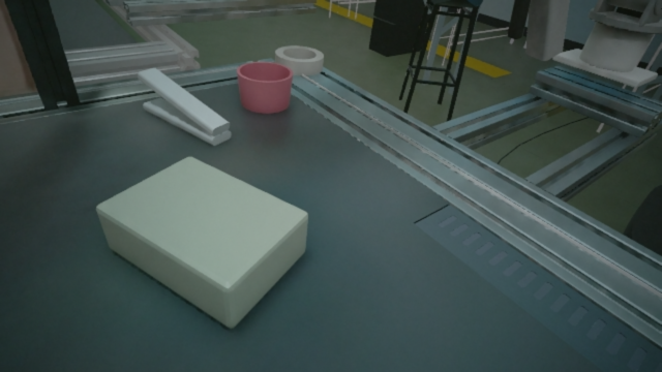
**Question:** If you measured from the camera, would the pale box @ <228, 251> or the tape roll @ <302, 62> be closer?
**Answer:** the pale box

**Question:** the depth at the white stapler @ <193, 121>?
**Answer:** 13.4 in

**Question:** What is the distance between the camera and the pink tub @ <264, 95>?
**Answer:** 15.2 in

**Question:** What distance is pixel <233, 81> from the camera at?
**Answer:** 18.0 in

